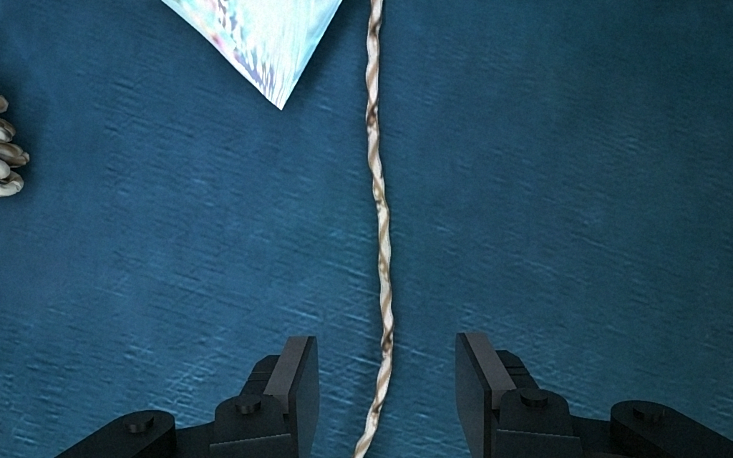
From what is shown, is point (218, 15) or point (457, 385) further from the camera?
point (218, 15)

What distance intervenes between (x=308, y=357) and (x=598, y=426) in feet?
0.207

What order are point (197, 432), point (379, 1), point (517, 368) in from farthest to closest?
point (379, 1) > point (517, 368) > point (197, 432)

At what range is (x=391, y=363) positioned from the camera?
24.6 centimetres

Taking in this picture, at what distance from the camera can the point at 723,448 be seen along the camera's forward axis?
9.5cm

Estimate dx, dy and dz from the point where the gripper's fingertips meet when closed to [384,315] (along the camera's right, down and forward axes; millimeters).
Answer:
(2, -3, 91)

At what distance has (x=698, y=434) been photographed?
99 mm

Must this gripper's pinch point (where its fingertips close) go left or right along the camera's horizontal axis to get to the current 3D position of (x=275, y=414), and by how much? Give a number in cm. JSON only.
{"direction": "left", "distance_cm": 2.2}

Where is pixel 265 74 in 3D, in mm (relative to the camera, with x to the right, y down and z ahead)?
(-36, -55, 216)

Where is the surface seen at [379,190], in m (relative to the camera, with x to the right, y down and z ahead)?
(0.005, -0.015, 0.238)

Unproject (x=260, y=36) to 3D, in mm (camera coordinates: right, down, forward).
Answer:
(-37, -66, 210)

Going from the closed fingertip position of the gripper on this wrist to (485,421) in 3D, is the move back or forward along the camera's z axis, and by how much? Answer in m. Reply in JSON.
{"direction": "back", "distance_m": 0.032}

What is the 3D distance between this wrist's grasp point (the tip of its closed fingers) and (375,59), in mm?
128

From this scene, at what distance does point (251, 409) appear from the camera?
0.111 meters

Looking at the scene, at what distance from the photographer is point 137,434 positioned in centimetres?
10.4

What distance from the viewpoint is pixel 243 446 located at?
0.294 feet

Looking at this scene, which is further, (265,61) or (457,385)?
(265,61)

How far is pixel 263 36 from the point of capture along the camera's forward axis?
211mm

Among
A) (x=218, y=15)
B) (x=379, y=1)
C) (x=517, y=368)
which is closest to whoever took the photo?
(x=517, y=368)

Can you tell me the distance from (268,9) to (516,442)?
16.8 cm

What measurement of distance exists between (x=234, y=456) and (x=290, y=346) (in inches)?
2.34

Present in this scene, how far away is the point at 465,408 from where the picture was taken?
143mm

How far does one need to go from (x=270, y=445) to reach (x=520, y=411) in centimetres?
4.6

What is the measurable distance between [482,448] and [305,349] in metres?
0.046

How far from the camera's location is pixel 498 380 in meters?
0.124

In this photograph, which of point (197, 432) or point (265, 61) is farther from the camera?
point (265, 61)
